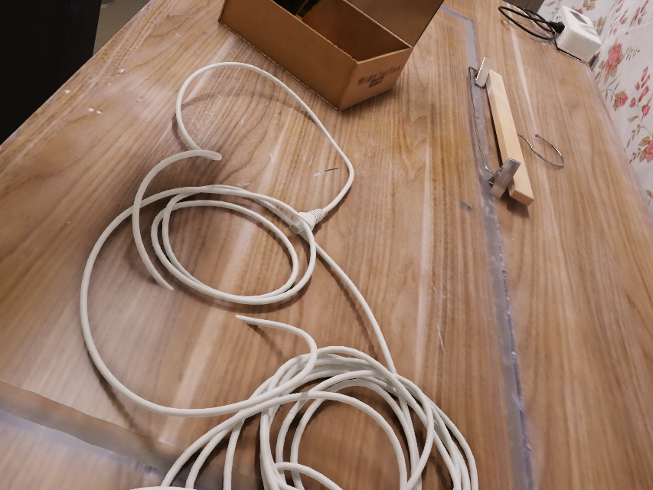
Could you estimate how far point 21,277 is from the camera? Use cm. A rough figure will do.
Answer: 45
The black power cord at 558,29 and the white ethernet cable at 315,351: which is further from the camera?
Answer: black power cord
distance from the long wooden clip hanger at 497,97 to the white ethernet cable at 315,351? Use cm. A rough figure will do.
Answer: 65
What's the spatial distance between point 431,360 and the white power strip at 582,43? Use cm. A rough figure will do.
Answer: 97
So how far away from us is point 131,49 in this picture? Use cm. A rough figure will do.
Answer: 72
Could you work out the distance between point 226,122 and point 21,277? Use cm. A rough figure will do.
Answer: 30
